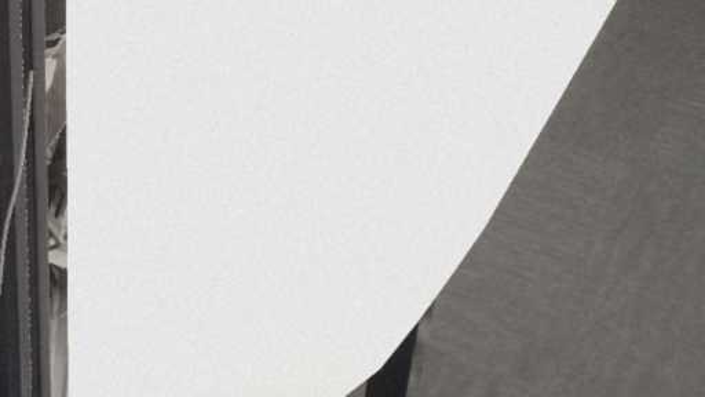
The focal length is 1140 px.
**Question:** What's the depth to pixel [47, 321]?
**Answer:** 49.6cm.

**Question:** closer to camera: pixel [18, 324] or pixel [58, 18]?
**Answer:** Pixel [18, 324].

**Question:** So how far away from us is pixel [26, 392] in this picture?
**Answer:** 49.8cm.

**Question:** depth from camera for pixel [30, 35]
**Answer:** 43.0cm.

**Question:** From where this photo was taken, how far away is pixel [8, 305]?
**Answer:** 47.5cm.

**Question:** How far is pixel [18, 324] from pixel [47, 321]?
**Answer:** 2.0cm.

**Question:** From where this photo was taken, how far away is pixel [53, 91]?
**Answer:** 54.1cm.

